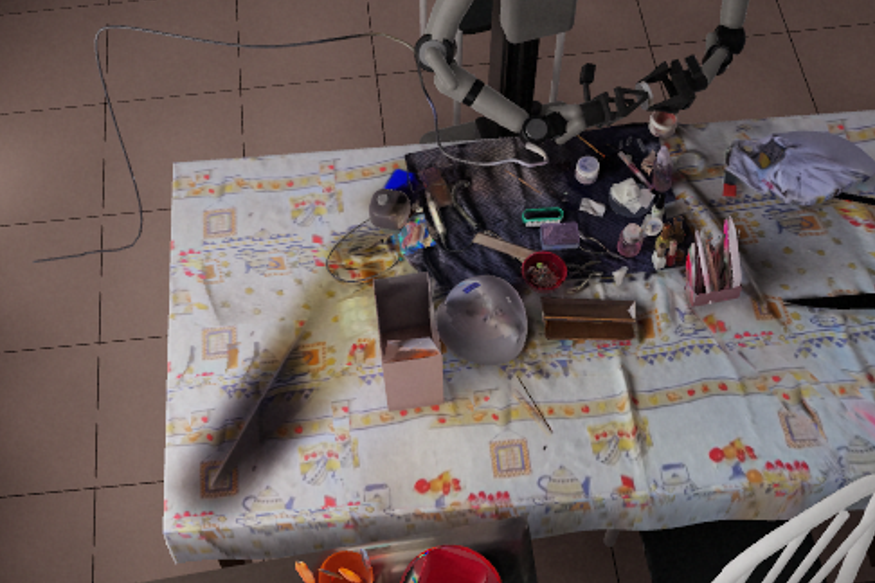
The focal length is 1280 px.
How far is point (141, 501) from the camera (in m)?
3.46
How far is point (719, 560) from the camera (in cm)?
276.7
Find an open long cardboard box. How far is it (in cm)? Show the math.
Position in the image: (616, 313)
Edge pixels: (541, 318), (635, 318)
Apparent size = 635 - 541 = 94 px
Physical size ≈ 20.8 cm
Distance from the camera = focal length · physical size / apparent size = 1280 · 20.8 / 94 = 283.2 cm
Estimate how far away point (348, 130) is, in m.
4.09
